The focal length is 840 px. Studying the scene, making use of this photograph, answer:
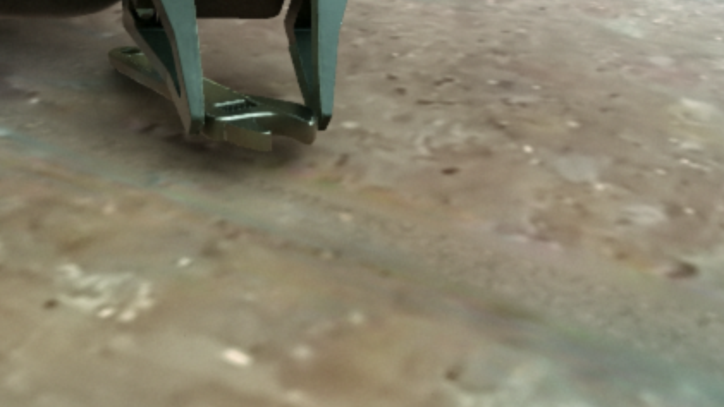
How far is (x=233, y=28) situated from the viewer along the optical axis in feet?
1.567

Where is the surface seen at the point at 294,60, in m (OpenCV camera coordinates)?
(-0.030, -0.063, 0.371)

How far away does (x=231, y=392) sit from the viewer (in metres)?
0.236

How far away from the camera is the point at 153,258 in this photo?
289mm

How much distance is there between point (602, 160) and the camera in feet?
1.165

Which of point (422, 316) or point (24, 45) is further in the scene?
point (24, 45)

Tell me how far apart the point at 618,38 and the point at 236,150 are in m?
0.238

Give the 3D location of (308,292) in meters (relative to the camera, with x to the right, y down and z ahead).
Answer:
(-0.018, 0.029, 0.275)

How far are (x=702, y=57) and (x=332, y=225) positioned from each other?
0.253 meters

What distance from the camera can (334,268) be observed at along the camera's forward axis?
28.7cm

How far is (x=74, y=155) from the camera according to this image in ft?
1.148

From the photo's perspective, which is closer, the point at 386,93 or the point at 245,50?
the point at 386,93

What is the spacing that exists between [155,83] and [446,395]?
0.213m

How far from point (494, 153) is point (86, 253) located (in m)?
0.171

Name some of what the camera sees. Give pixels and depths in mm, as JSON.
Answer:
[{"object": "adjustable wrench", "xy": [296, 119], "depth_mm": 328}]

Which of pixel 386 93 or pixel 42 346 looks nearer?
pixel 42 346

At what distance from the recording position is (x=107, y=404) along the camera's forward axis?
231mm

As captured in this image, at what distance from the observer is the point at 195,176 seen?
337mm
